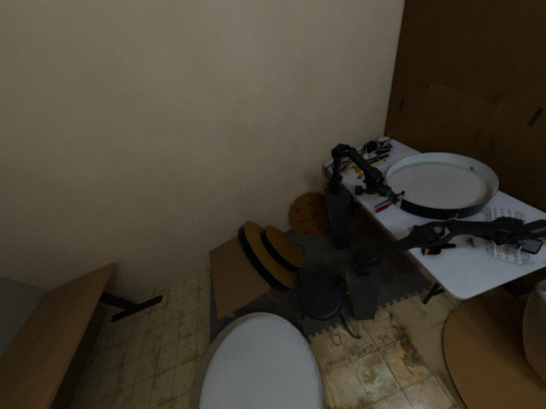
Depth difference? the black stool at pixel (322, 298) vs. the white domed sheet at pixel (516, 254).
About 38.0 centimeters

Depth difference? the yellow-brown disc at pixel (278, 244) vs. the large round shallow container at pixel (422, 182).
About 48.6 centimeters

Depth difference? the surface at (155, 170) vs. the surface at (40, 46).
About 50.6 centimeters

Depth difference? the surface at (253, 172) vs. the surface at (514, 114).
About 71.3 centimeters

What's the range from the camera to the surface at (514, 383)?
About 99.2 centimeters

